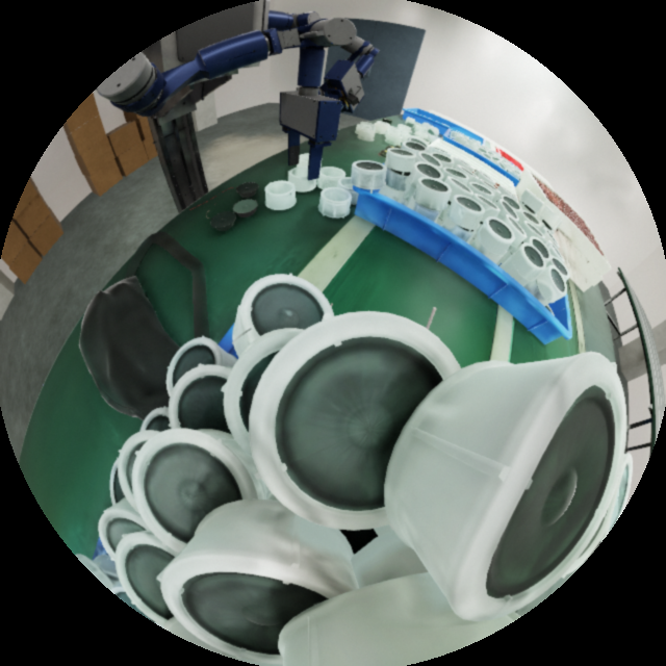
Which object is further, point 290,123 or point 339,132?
point 339,132

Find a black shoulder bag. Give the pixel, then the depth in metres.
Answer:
[136,341], 0.240 metres

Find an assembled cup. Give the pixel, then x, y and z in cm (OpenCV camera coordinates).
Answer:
(554, 450), at (3.8, 2.0, 2.4)

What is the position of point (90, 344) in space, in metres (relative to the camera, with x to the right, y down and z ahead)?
(-0.320, 0.016, 0.190)

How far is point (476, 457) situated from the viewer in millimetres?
27

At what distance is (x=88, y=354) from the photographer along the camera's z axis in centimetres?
18.6

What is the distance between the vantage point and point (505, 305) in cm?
39.0

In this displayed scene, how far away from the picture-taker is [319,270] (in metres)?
0.372

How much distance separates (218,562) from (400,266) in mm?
437

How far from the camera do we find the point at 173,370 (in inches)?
6.75

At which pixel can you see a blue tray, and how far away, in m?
(418,225), 0.381 m

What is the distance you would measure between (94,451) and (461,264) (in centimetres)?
72.8

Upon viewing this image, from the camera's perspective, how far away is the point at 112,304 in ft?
0.763

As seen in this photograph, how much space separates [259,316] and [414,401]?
0.105 meters

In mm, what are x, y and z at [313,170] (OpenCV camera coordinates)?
(-40, -334, 401)

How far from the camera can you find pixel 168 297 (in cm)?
32.3

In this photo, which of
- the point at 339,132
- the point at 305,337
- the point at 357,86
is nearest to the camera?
the point at 305,337

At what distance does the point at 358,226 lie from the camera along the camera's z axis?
43.1 cm

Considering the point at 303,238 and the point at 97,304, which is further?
the point at 303,238

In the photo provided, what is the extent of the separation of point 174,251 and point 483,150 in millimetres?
1356
